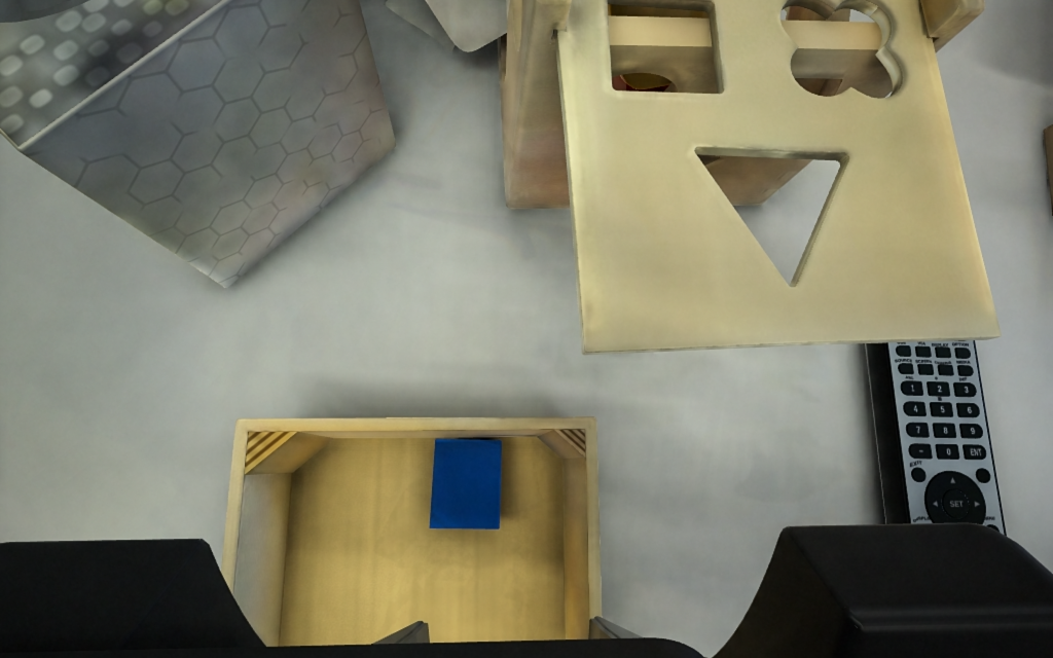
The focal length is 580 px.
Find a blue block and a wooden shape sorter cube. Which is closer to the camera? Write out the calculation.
Blue block: at (473, 462), depth ≈ 25.4 cm
Wooden shape sorter cube: at (646, 192), depth ≈ 16.7 cm
Compare the depths: 16.7 < 25.4
Closer to the camera: wooden shape sorter cube
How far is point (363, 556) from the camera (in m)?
0.26
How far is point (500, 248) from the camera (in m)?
0.30
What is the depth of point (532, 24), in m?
0.17
